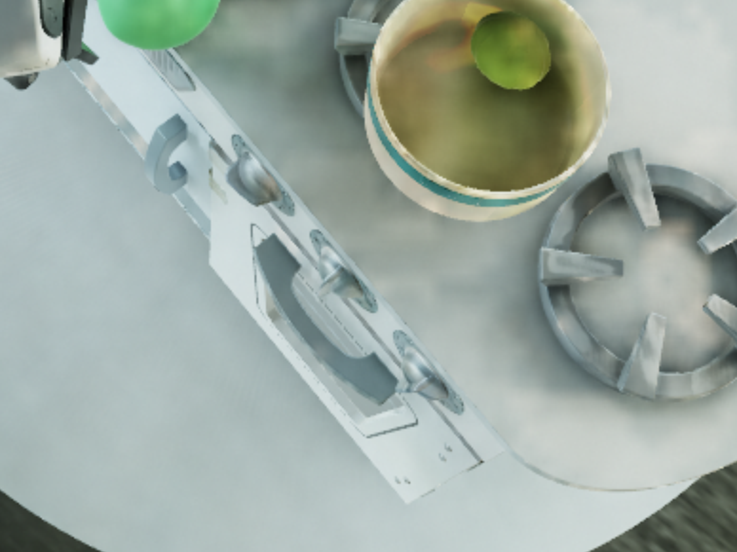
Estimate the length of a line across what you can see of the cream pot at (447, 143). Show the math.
True span ≈ 13.0 cm
Edges: (393, 182), (569, 5)
Apparent span = √((569 − 393)² + (182 − 5)²) = 250 px
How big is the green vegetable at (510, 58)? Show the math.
True span ≈ 4.2 cm
Edges: (510, 11), (510, 89)
Apparent span = 89 − 11 = 78 px
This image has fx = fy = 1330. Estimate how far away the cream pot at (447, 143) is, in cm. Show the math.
Distance = focal length × true span ÷ apparent span = 1330 × 13.0 ÷ 250 = 69.2 cm
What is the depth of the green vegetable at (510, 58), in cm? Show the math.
Distance = focal length × true span ÷ apparent span = 1330 × 4.2 ÷ 78 = 71.6 cm
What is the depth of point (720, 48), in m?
0.789
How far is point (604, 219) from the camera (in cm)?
74.3
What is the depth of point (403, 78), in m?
0.729
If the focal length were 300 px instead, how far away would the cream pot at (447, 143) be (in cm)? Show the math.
Distance = focal length × true span ÷ apparent span = 300 × 13.0 ÷ 250 = 15.6 cm
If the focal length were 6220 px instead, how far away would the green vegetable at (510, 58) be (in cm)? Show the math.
Distance = focal length × true span ÷ apparent span = 6220 × 4.2 ÷ 78 = 334.9 cm
